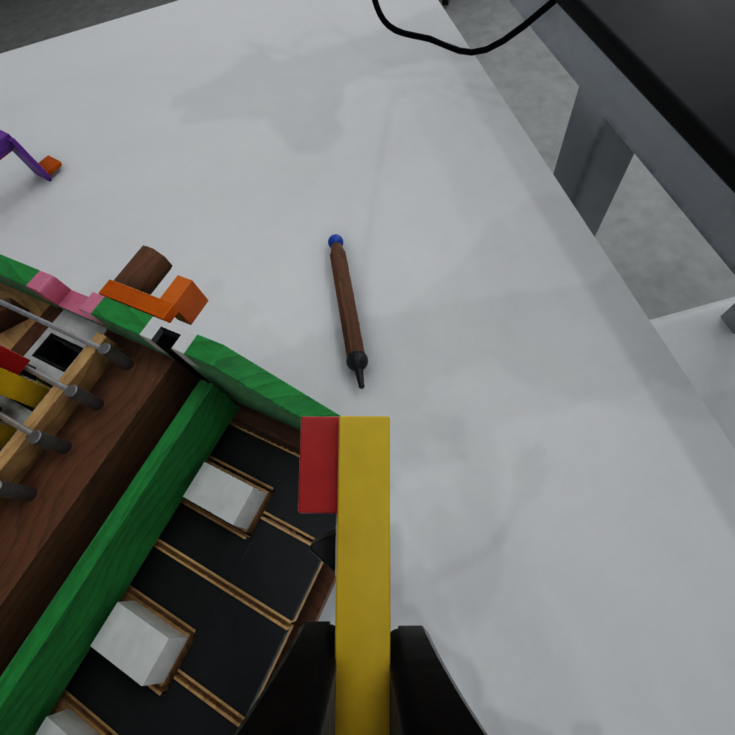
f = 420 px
**Question:** I'd like to know the distance between the long yellow block at (347, 483) and the prop at (354, 351).
A. 36.1 cm
B. 18.8 cm
**Answer:** B

**Question:** I'd like to know the distance between the spot at (303, 686) and the spot at (331, 244).
A. 27.4 cm
B. 19.5 cm
C. 38.4 cm
**Answer:** A

**Question:** I'd like to know the distance between the spot at (19, 499) and the spot at (131, 376).
A. 8.6 cm
B. 5.0 cm
**Answer:** B

**Question:** I'd like to know the distance between the spot at (59, 670) and the spot at (630, 182).
A. 109.8 cm
B. 154.5 cm
**Answer:** B

**Question:** distance camera the spot at (19, 499)
A. 28.9 cm
B. 13.4 cm
C. 62.0 cm
**Answer:** B

**Question:** Which sits closer to the camera, the long yellow block at (347, 483) or the spot at (721, 194), in this frame?
A. the spot at (721, 194)
B. the long yellow block at (347, 483)
**Answer:** B

**Question:** Could you figure out which of the spot at (303, 686) and the spot at (630, 182) is farther away?
A. the spot at (630, 182)
B. the spot at (303, 686)
**Answer:** A

**Question:** What's the depth to the prop at (354, 351)?
A. 25.0 cm
B. 89.6 cm
C. 58.6 cm
D. 38.3 cm
**Answer:** A

